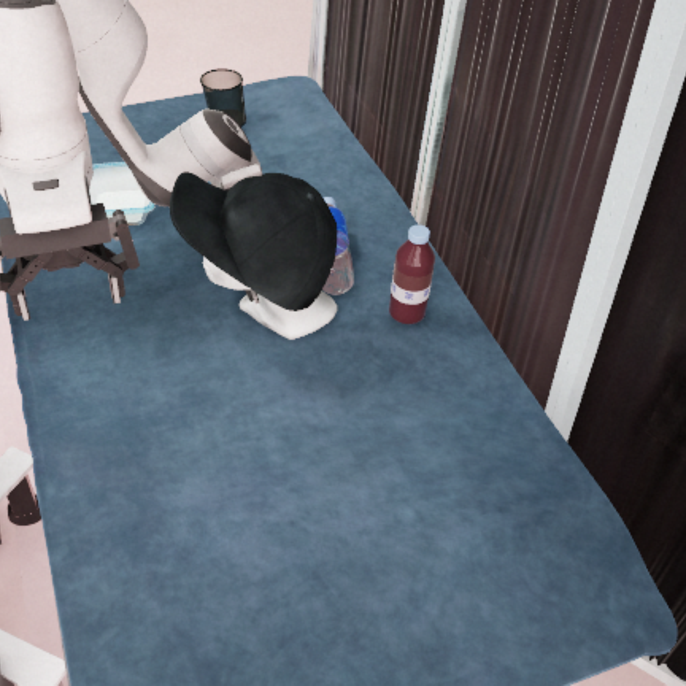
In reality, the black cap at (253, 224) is 6.1 inches wide.
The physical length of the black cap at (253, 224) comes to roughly 9.7 inches.
